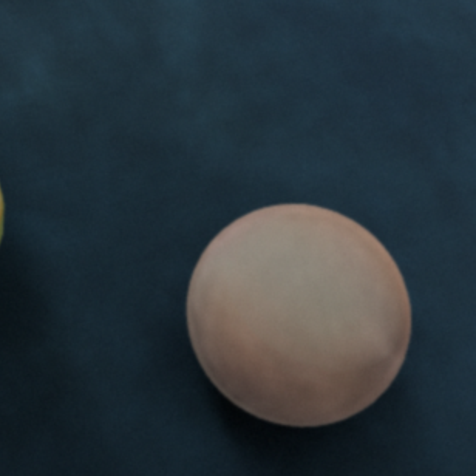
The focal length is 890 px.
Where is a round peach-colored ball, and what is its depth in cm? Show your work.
Location: (275, 343)
Edges: (187, 315), (411, 315)
Span in the image = 411 − 187 = 224 px
Actual span ≈ 6.0 cm
Depth = focal length × actual span / span in the image = 890 × 6.0 / 224 = 23.8 cm
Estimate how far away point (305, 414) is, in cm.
23.3
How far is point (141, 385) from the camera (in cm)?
26.1
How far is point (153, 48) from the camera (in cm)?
34.9
